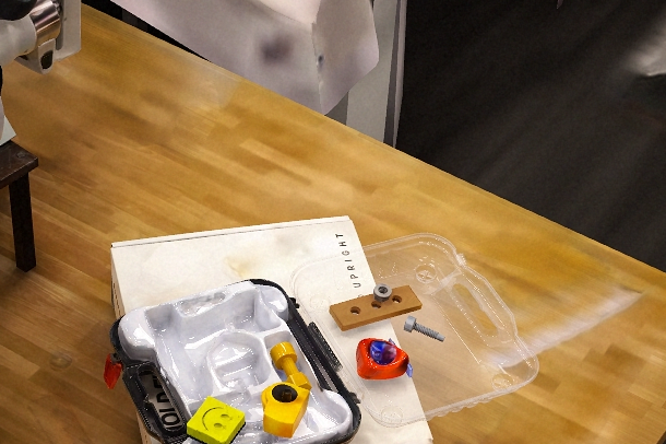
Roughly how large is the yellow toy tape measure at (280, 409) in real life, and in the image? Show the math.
Actual size ≈ 6.8 cm
Opposite edges: (272, 435), (290, 382)
Size in the image = √((290 - 272)² + (435 - 382)²) = 56 px
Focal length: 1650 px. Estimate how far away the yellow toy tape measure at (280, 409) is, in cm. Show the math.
Depth = focal length × actual size / size in the image = 1650 × 6.8 / 56 = 200.4 cm
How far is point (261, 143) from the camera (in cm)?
254.1
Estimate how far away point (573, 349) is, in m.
2.27
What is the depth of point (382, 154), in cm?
254.8
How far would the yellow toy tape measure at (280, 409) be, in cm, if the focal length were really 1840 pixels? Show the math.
Depth = focal length × actual size / size in the image = 1840 × 6.8 / 56 = 223.4 cm
